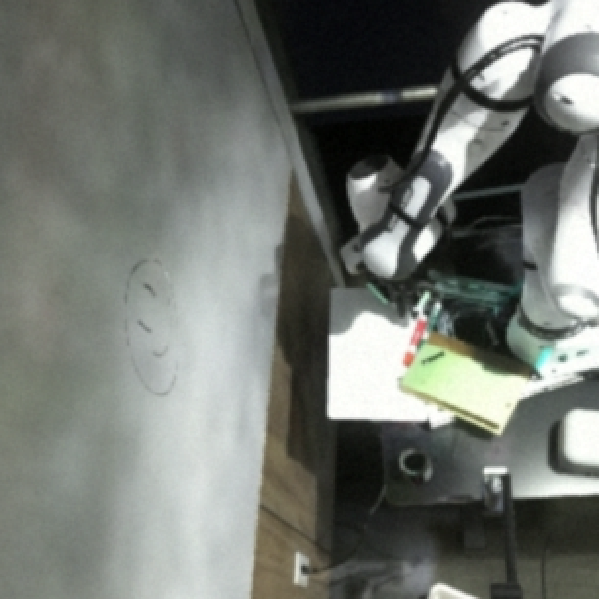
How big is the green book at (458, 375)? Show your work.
Real span ≈ 21.9 cm
Endpoints: (415, 357), (517, 401)
Span in pixels = √((517 - 415)² + (401 - 357)²) = 111 px
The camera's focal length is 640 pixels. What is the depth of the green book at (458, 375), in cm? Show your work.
Distance from the camera = focal length · real span / span in pixels = 640 · 21.9 / 111 = 126.3 cm
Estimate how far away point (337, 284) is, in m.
2.38
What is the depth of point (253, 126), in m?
1.41
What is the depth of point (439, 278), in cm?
137.3
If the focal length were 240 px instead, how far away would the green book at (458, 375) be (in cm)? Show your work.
Distance from the camera = focal length · real span / span in pixels = 240 · 21.9 / 111 = 47.4 cm
